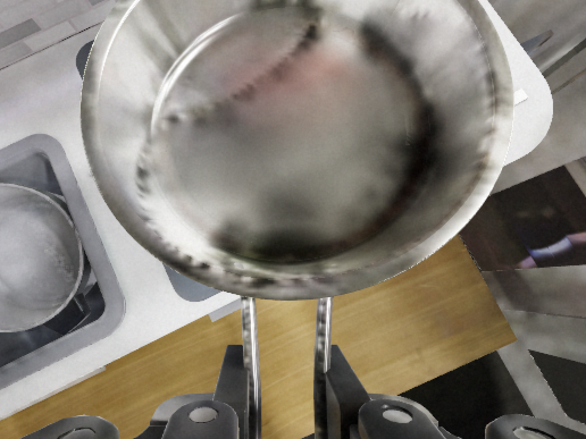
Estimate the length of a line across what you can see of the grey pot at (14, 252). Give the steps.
Real span ≈ 12.5 cm
Edges: (6, 332), (13, 183)
Apparent span = sqrt((13 - 6)^2 + (332 - 183)^2) = 149 px
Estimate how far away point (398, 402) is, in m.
0.06
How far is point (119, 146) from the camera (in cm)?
9.9
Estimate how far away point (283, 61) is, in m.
0.12
